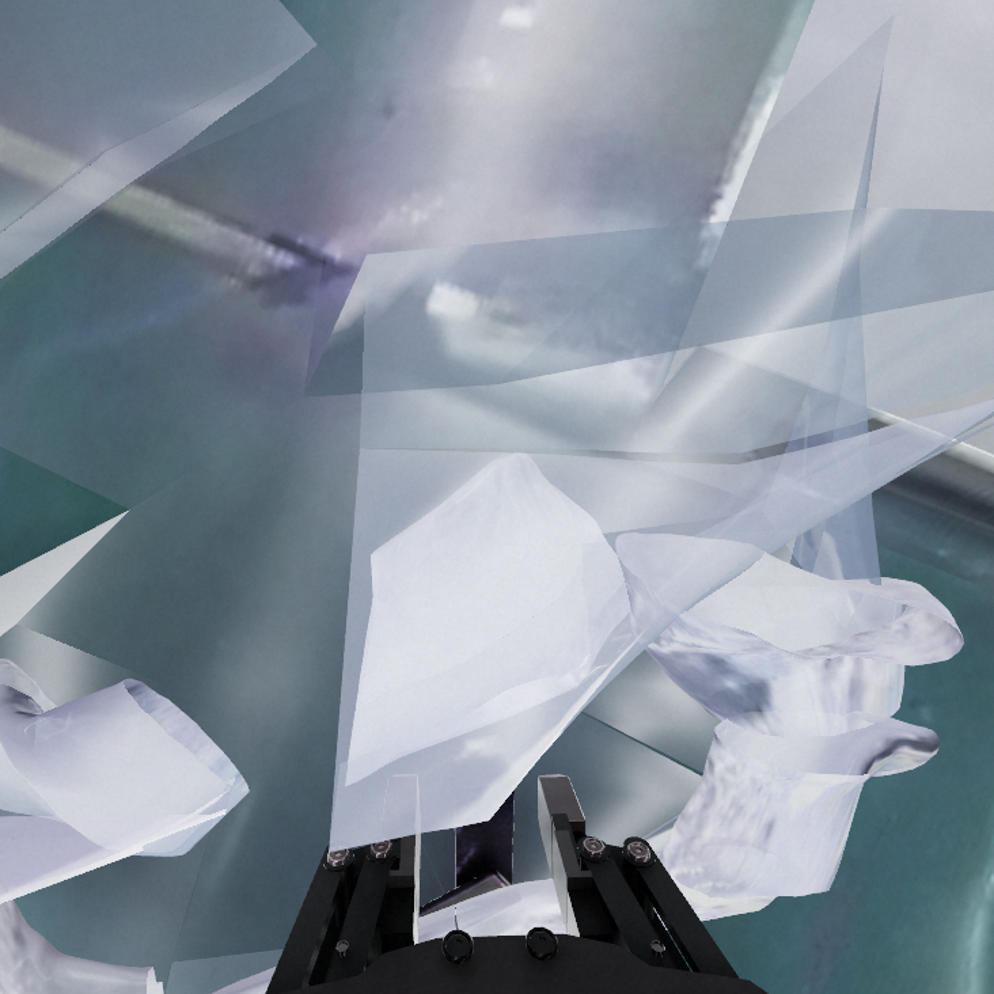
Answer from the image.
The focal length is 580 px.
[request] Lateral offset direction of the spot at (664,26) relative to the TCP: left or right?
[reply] Right.
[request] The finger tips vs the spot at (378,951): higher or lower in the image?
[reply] Higher.
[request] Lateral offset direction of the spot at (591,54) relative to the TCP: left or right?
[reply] Right.
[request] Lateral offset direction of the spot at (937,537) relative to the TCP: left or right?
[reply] Right.
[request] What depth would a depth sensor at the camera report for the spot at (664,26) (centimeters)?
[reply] 20cm.
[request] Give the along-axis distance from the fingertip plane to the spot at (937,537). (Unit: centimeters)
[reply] 4cm.
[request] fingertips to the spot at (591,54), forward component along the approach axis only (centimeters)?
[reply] 8cm.
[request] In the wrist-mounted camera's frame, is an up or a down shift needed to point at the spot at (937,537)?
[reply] Up.
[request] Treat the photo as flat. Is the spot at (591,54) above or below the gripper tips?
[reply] Above.
